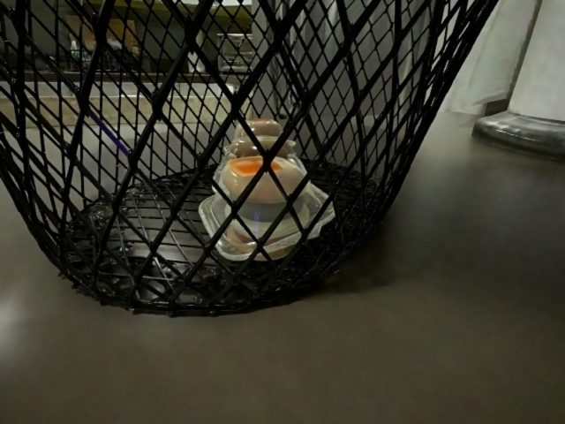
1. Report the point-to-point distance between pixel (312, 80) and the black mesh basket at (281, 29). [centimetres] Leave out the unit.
84.5
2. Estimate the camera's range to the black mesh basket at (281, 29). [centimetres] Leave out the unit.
4.0
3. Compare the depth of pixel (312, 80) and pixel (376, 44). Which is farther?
pixel (312, 80)
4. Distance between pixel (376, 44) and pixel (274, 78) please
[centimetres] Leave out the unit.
79.2
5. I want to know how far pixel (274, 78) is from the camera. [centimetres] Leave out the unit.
88.4
